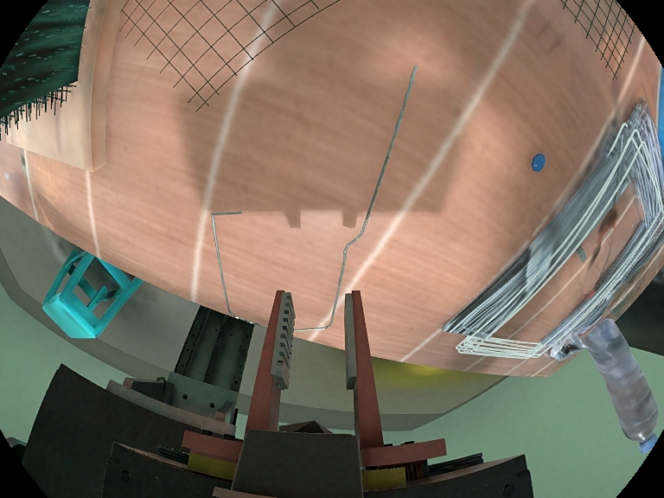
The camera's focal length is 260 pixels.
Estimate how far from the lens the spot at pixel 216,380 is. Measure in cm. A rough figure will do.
approx. 48 centimeters
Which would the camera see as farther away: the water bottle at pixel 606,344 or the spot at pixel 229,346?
the spot at pixel 229,346
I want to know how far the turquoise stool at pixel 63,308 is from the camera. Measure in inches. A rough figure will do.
approx. 30 inches
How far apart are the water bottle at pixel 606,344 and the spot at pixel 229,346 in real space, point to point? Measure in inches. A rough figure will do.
approx. 30 inches
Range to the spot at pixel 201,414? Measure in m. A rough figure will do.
approx. 0.36 meters
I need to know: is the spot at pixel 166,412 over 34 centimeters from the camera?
no
